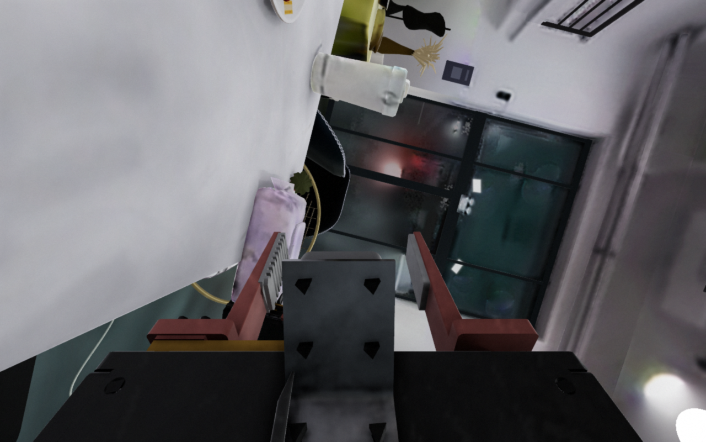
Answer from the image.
> From where this photo was taken, how far away is the white drink container near x=331, y=83?
[A] 97.4 cm
[B] 49.1 cm
[C] 12.5 cm
[D] 24.8 cm
B
> Compute the depth of the gold chair near x=312, y=242 in camera coordinates.
[A] 115.6 cm
[B] 75.5 cm
A
> Say the depth of the spot at pixel x=338, y=279.
[A] 15.5 cm
[B] 10.3 cm
[C] 4.5 cm
[D] 6.8 cm
D
> Could you work out the distance between the gold chair near x=312, y=242 and the white drink container near x=331, y=83?
[A] 16.8 cm
[B] 35.5 cm
[C] 75.1 cm
C
> In terms of distance to the camera, which is greater: the spot at pixel x=252, y=367 or the spot at pixel x=6, y=430?
[A] the spot at pixel x=6, y=430
[B] the spot at pixel x=252, y=367
A
> Judging from the image, how far is the spot at pixel x=6, y=430 from the spot at pixel x=121, y=375?
[A] 88.0 cm
[B] 883.5 cm
[C] 409.5 cm
[D] 189.8 cm
A
